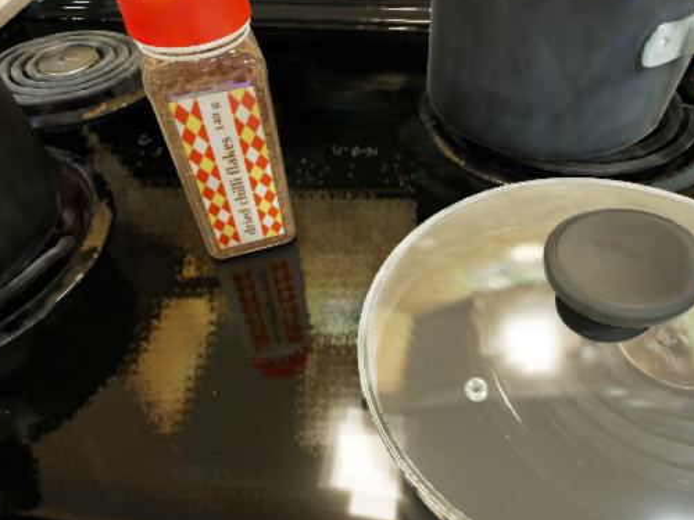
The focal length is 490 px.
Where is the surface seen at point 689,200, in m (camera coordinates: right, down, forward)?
(0.173, -0.029, 0.249)

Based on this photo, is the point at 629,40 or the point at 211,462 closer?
the point at 211,462

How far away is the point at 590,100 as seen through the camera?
301 millimetres

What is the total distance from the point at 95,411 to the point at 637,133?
36.6 centimetres

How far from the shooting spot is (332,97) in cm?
44.0

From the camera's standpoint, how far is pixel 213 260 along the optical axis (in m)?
0.310

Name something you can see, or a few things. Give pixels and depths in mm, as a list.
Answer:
- saucepan [594,82]: 293 mm
- glass lid [529,332]: 192 mm
- bottle [200,81]: 232 mm

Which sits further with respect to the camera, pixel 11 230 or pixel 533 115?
pixel 533 115

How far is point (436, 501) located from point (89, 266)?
0.824 ft

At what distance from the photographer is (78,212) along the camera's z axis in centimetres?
38.2

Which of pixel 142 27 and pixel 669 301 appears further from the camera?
pixel 142 27

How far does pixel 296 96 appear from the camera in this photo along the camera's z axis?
0.444 metres

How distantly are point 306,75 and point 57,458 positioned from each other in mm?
371

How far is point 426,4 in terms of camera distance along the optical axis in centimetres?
52.7

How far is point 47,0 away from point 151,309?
49.4 centimetres

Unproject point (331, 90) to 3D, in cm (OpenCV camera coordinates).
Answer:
(-1.4, -14.5, 44.8)

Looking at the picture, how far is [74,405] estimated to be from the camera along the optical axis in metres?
0.243

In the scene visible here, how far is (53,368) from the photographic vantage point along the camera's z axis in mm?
260
